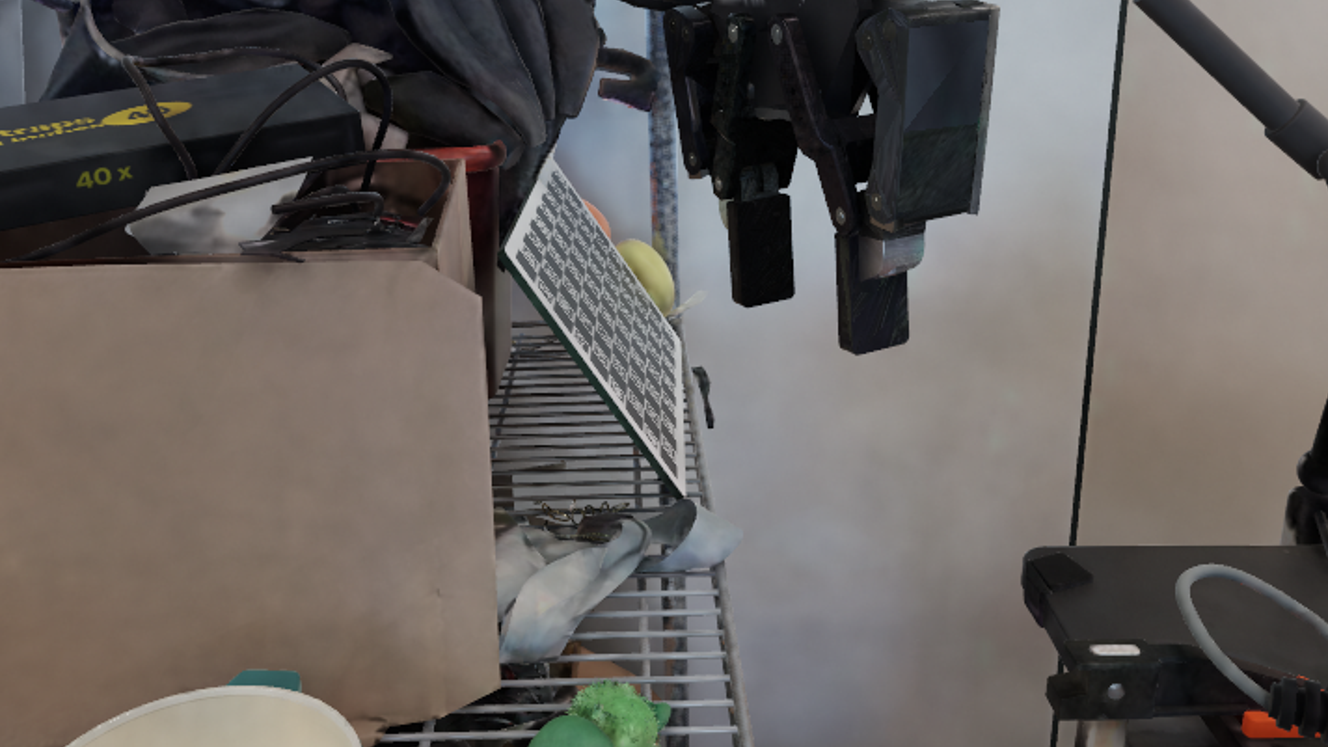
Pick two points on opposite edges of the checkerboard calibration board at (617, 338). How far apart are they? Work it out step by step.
Physical span ~ 20.2 cm
Edge pixels: (522, 203), (683, 432)
Apparent span = sqrt((683 - 522)**2 + (432 - 203)**2) = 280 px
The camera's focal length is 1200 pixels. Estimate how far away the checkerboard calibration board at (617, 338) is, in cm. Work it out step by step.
Distance from the camera = focal length * physical span / apparent span = 1200 * 20.2 / 280 = 86.6 cm
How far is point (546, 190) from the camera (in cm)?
91.5
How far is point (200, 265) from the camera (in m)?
0.572
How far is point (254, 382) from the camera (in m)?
0.575
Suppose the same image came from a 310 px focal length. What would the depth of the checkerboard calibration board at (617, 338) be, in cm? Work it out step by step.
Distance from the camera = focal length * physical span / apparent span = 310 * 20.2 / 280 = 22.4 cm
